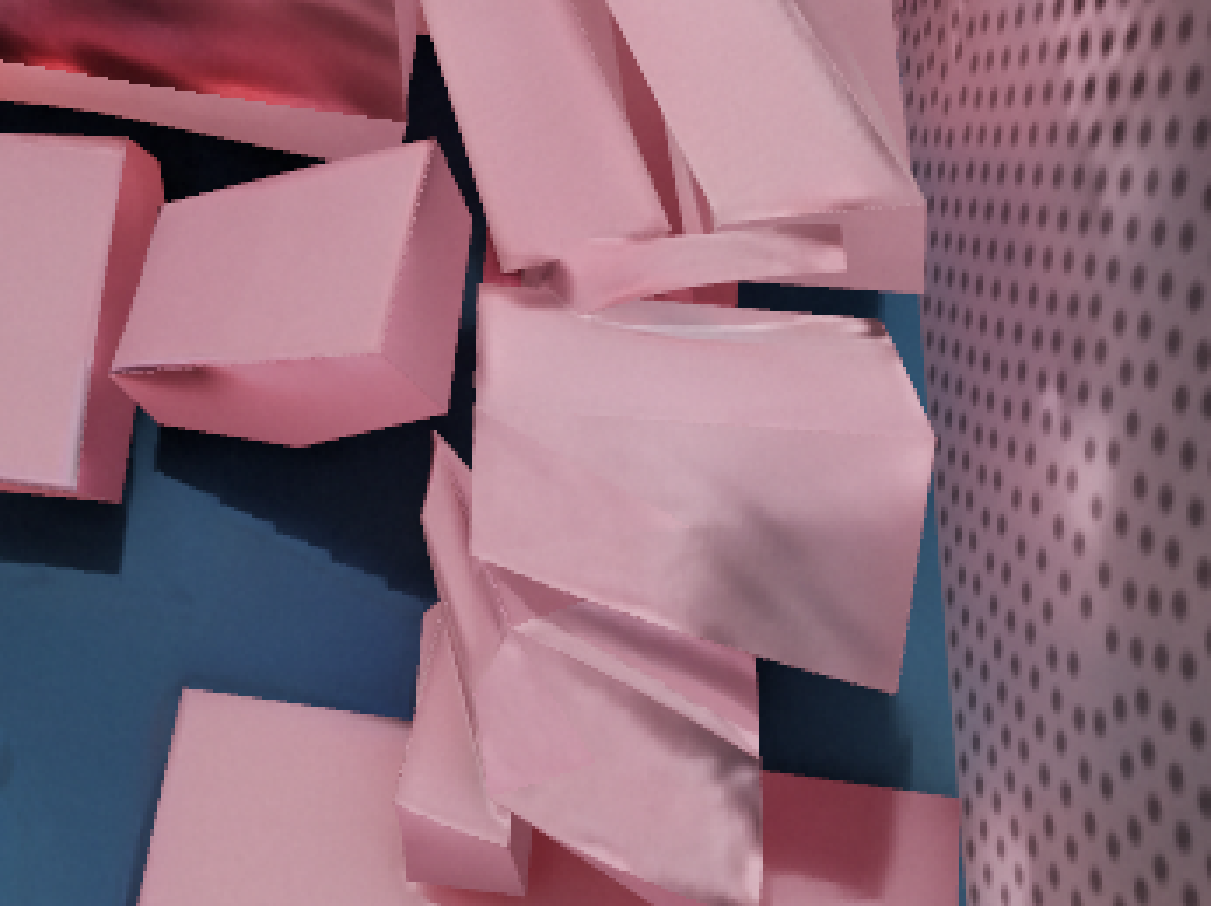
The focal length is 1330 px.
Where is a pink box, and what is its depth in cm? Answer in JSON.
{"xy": [313, 267], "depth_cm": 33.0}
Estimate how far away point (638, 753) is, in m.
0.29
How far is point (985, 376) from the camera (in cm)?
34.1
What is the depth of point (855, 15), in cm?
31.2
